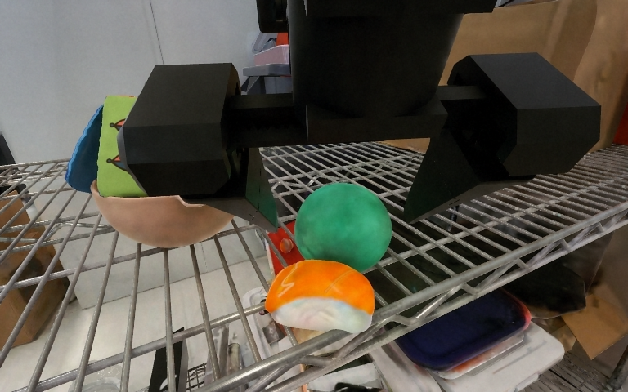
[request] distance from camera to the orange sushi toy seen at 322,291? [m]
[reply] About 0.151 meters.
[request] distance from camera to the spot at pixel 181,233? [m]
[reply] Estimated at 0.222 meters.
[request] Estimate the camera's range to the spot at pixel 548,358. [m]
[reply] I'd estimate 0.589 meters.
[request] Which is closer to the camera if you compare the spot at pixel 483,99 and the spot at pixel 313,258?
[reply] Going with the spot at pixel 483,99.
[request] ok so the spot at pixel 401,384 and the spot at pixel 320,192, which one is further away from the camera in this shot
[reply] I'd go with the spot at pixel 401,384.
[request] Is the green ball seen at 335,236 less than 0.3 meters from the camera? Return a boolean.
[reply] True
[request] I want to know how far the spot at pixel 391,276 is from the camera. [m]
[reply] That's 0.202 meters.
